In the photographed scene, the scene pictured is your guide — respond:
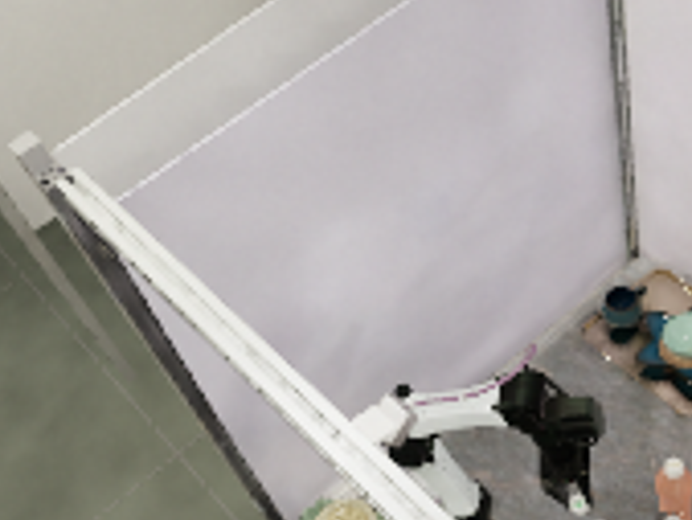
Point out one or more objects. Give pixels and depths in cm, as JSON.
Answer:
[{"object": "blue star-shaped dish", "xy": [653, 325], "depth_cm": 220.5}]

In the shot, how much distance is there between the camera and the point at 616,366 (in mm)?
2199

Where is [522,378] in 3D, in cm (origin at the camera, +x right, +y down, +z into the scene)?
(27.4, 18.6, 159.1)

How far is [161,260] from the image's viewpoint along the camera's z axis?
1.292 meters

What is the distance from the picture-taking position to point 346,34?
1.881 metres

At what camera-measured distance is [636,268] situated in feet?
7.754

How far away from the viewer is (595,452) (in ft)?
6.798

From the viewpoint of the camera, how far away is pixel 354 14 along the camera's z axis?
1871mm

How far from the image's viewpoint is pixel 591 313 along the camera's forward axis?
7.583 ft

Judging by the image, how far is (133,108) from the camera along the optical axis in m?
1.687
